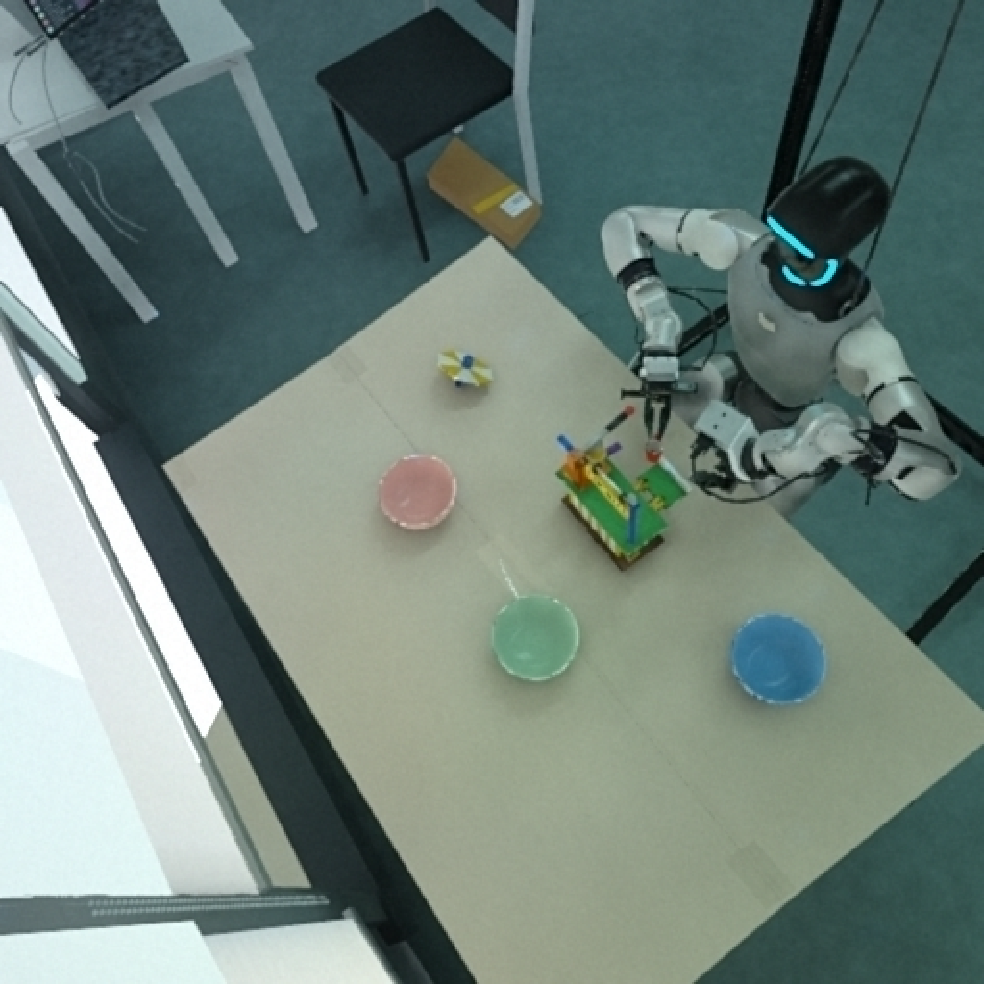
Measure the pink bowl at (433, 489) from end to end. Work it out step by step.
True span ≈ 12.9 cm
Edge pixels: (379, 492), (455, 492)
Apparent span = 455 − 379 = 76 px
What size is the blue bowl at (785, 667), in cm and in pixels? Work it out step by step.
True span ≈ 13.2 cm
Edge pixels: (730, 658), (825, 658)
Apparent span = 825 − 730 = 95 px
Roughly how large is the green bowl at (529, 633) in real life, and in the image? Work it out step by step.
True span ≈ 13.2 cm
Edge pixels: (492, 637), (578, 637)
Apparent span = 578 − 492 = 86 px
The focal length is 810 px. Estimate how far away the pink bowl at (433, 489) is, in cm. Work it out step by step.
Distance from the camera = focal length × true span ÷ apparent span = 810 × 12.9 ÷ 76 = 137.5 cm
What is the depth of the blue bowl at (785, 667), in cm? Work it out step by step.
Distance from the camera = focal length × true span ÷ apparent span = 810 × 13.2 ÷ 95 = 112.5 cm
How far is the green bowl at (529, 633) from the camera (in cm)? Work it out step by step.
Distance from the camera = focal length × true span ÷ apparent span = 810 × 13.2 ÷ 86 = 124.3 cm
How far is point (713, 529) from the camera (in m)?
1.32
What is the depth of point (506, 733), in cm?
122.2
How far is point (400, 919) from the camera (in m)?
1.72
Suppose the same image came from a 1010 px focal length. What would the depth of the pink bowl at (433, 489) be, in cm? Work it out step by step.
Distance from the camera = focal length × true span ÷ apparent span = 1010 × 12.9 ÷ 76 = 171.4 cm
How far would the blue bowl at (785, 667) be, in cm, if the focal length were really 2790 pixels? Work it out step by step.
Distance from the camera = focal length × true span ÷ apparent span = 2790 × 13.2 ÷ 95 = 387.7 cm
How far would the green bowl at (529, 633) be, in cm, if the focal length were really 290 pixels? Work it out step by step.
Distance from the camera = focal length × true span ÷ apparent span = 290 × 13.2 ÷ 86 = 44.5 cm
